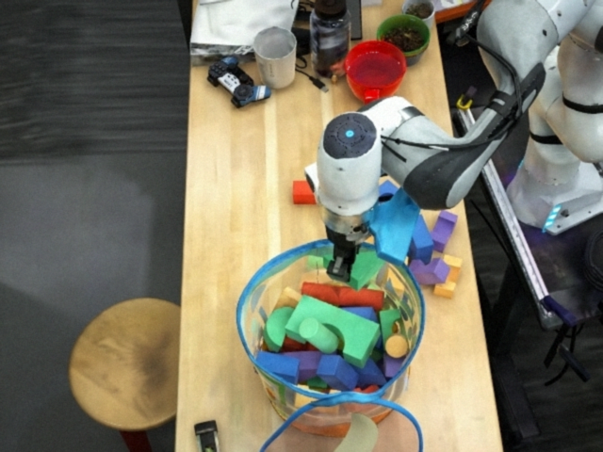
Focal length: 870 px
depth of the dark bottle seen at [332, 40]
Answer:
192 centimeters
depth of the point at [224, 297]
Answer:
176 centimeters
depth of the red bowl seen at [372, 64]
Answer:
200 centimeters
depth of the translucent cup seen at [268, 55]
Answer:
203 centimeters
